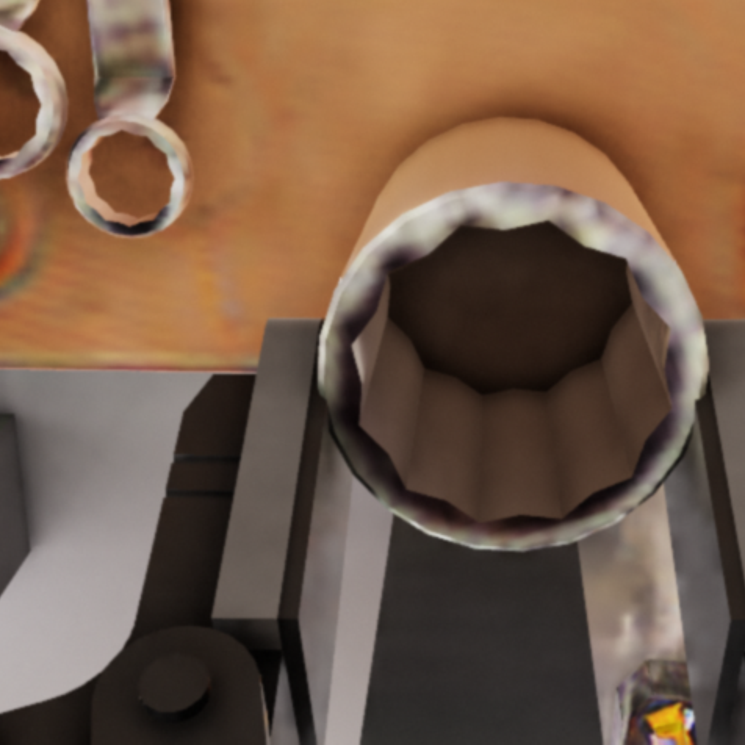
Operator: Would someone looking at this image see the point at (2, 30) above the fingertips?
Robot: yes
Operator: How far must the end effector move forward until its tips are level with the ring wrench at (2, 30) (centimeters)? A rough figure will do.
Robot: 3
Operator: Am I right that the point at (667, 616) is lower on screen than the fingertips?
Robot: yes
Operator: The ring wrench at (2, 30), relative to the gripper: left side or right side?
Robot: left
